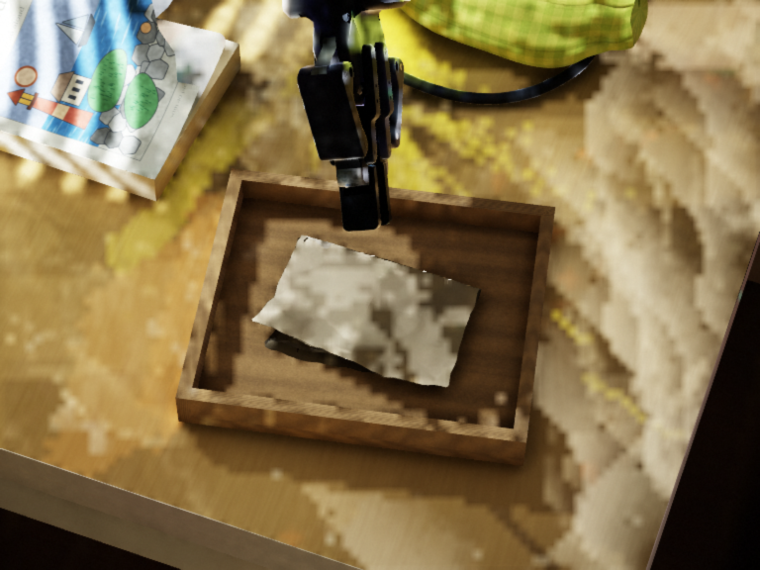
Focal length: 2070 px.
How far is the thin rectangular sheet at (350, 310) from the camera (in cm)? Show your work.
True span: about 11.6 cm
Endpoints: (276, 289), (460, 343)
Apparent span = sqrt((460 - 276)^2 + (343 - 289)^2) = 192 px
Distance from the camera = focal length * true span / apparent span = 2070 * 11.6 / 192 = 125.1 cm
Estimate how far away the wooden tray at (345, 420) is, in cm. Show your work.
True span: about 19.2 cm
Endpoints: (189, 401), (526, 444)
Apparent span = sqrt((526 - 189)^2 + (444 - 401)^2) = 340 px
Distance from the camera = focal length * true span / apparent span = 2070 * 19.2 / 340 = 116.9 cm
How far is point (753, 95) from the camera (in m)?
1.347
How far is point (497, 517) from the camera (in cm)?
116.0
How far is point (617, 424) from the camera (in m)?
1.197
